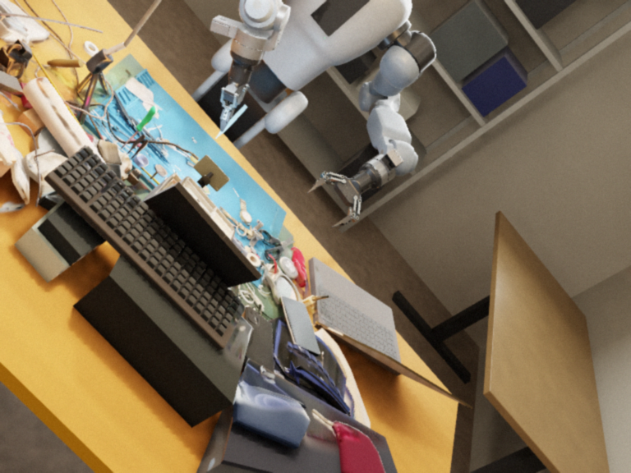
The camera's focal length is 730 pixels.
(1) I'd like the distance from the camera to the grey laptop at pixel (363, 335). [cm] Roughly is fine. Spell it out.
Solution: One hundred eighty-nine centimetres.
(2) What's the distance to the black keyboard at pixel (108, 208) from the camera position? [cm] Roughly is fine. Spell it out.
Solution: One hundred twenty-four centimetres.
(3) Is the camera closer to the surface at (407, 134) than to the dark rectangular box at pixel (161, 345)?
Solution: No.
